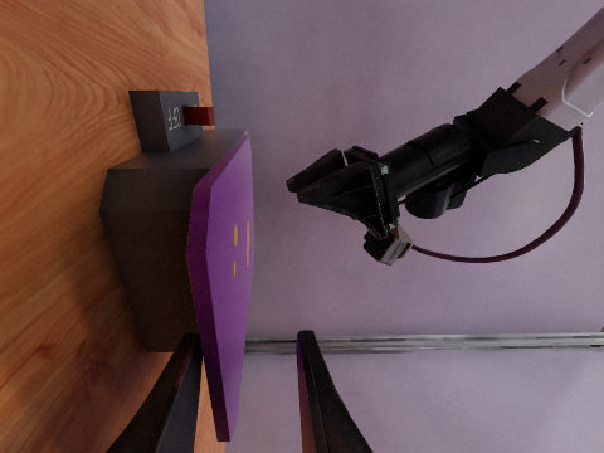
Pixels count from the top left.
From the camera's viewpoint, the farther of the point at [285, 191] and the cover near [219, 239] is the point at [285, 191].
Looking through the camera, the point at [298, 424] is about 49.6 cm away.
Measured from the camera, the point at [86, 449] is 10.3 cm away.
